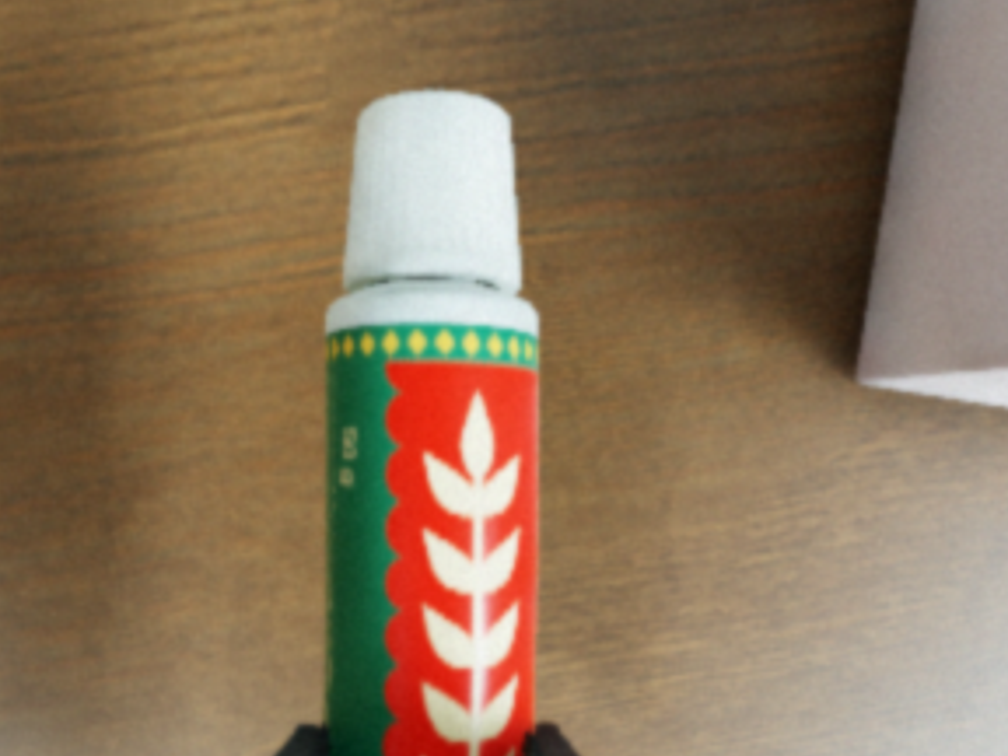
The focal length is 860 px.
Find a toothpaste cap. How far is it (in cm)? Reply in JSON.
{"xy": [463, 180], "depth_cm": 7.9}
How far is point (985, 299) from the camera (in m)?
0.12
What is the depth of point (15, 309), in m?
0.15
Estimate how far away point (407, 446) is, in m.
0.08
